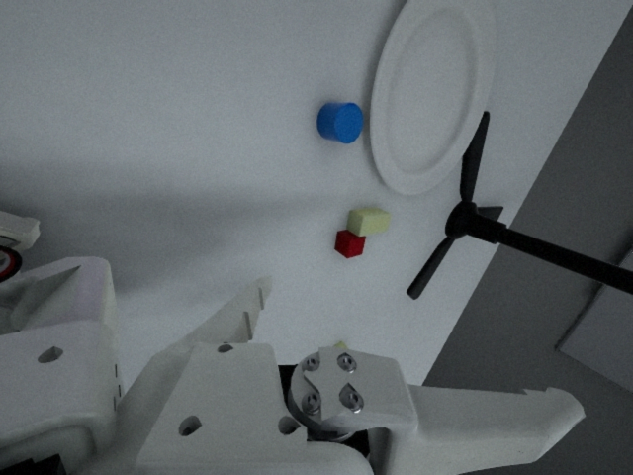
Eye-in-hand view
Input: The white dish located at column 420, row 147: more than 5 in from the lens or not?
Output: Yes
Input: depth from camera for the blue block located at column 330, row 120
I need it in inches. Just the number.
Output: 6.4
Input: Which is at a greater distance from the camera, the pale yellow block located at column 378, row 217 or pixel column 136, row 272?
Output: pale yellow block located at column 378, row 217
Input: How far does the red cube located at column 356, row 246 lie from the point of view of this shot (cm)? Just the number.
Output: 22.9
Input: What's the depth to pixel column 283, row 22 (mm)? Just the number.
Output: 138
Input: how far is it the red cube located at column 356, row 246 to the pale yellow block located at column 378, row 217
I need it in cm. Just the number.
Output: 3.5
